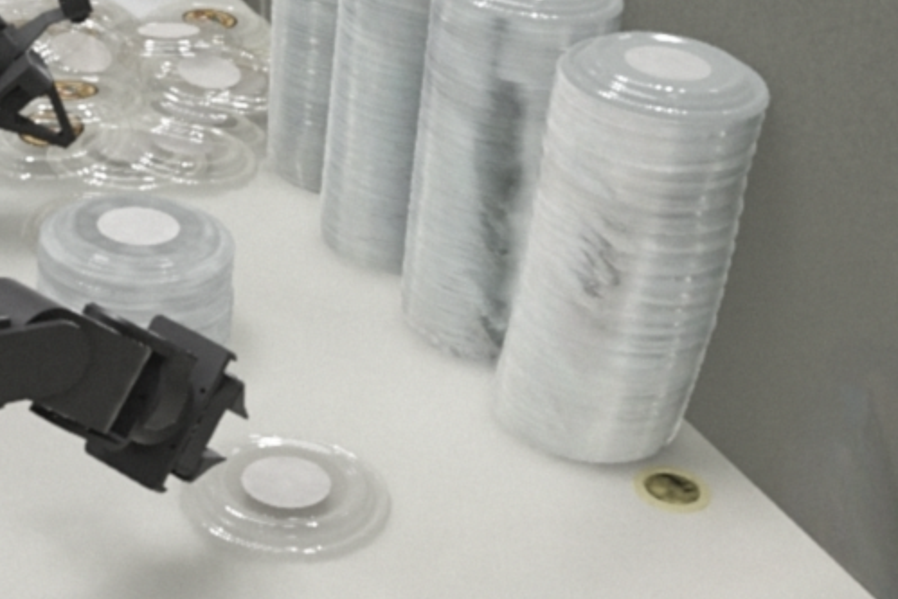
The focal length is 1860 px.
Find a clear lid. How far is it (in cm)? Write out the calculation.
Pixel: (265, 513)
Opposite edges: (178, 497), (390, 497)
Size in pixels = 390 − 178 = 212 px
Actual size ≈ 15.3 cm
Depth = focal length × actual size / size in pixels = 1860 × 15.3 / 212 = 134.2 cm
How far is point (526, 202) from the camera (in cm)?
150.1
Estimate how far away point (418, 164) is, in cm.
154.4
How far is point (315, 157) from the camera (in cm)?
179.3
